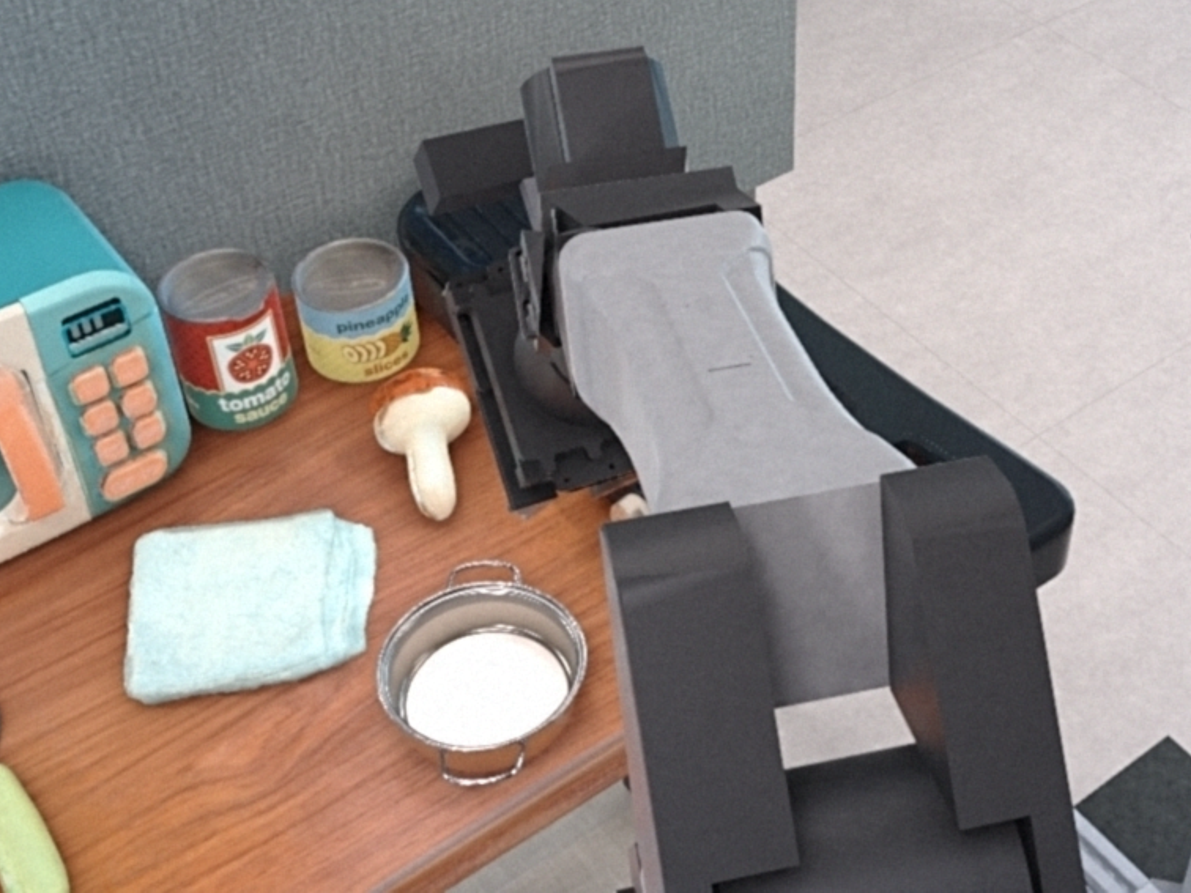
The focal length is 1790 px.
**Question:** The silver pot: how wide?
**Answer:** 9.8 cm

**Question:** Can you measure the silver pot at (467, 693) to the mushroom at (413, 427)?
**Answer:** 16.3 cm

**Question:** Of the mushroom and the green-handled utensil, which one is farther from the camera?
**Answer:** the mushroom

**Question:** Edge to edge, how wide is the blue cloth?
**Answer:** 12.2 cm

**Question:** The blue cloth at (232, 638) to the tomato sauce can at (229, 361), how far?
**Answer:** 16.3 cm

